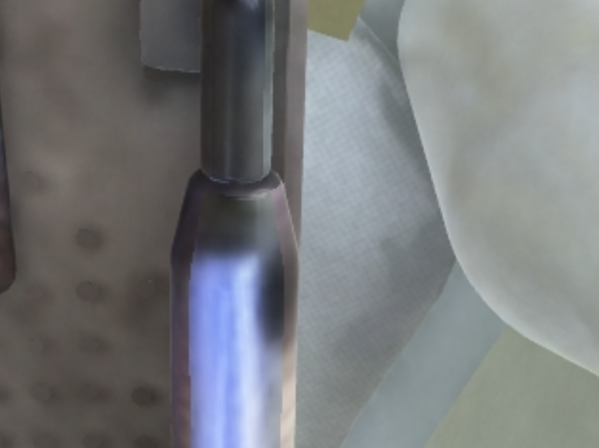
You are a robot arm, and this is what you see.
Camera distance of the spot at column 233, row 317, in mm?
Around 80 mm
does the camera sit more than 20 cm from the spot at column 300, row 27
No
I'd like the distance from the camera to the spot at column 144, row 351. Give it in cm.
Around 10.7 cm
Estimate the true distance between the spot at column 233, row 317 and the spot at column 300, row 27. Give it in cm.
Around 2.4 cm
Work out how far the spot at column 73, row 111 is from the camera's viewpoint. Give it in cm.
Around 9.8 cm
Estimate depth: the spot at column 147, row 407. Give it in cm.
Around 10.9 cm
